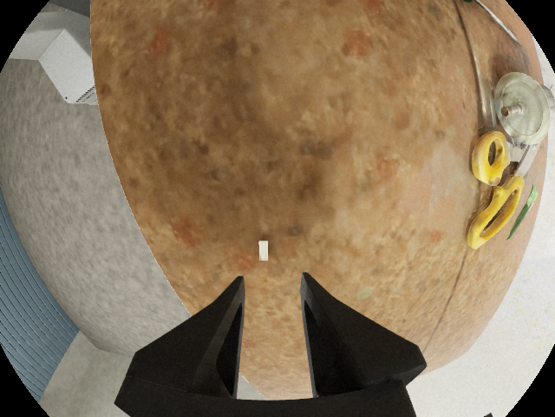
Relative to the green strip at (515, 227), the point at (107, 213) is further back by 0.822 m.
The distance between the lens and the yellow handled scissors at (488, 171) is 0.108 m.
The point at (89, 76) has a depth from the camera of 0.384 m.
